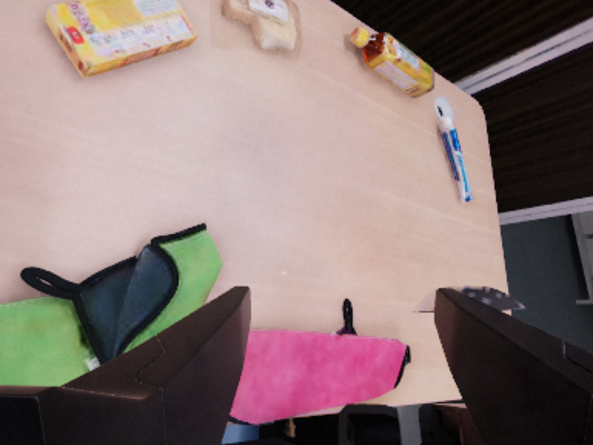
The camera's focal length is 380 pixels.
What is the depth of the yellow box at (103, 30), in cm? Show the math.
True size ≈ 15.2 cm
Opposite edges: (60, 44), (181, 7)
Size in the image = √((181 − 60)² + (44 − 7)²) = 127 px
Depth = focal length × true size / size in the image = 380 × 15.2 / 127 = 45.5 cm
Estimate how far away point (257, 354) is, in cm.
45.1
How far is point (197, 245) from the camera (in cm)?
42.6
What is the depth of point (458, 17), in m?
1.109
